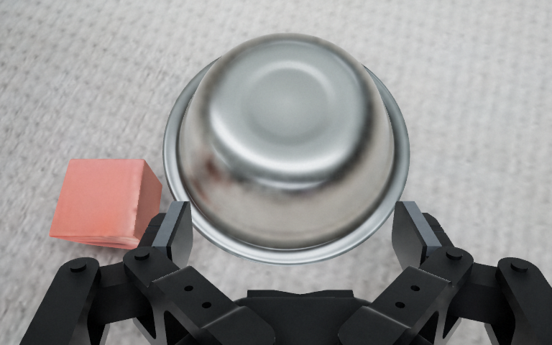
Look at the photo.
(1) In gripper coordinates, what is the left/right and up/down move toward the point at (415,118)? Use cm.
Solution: The in-plane displacement from the gripper axis to the point at (415,118) amounts to 7.1 centimetres right and 2.2 centimetres up.
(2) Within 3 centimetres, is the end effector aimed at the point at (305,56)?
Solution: No
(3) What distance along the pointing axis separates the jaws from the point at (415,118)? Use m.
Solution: In the gripper's forward direction, the gap from the tips to the point at (415,118) measures 0.069 metres.
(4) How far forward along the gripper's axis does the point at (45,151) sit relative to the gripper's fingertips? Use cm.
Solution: To be level with the point at (45,151), the gripper must still advance 5.6 centimetres.
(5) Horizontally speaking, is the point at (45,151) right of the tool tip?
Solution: No
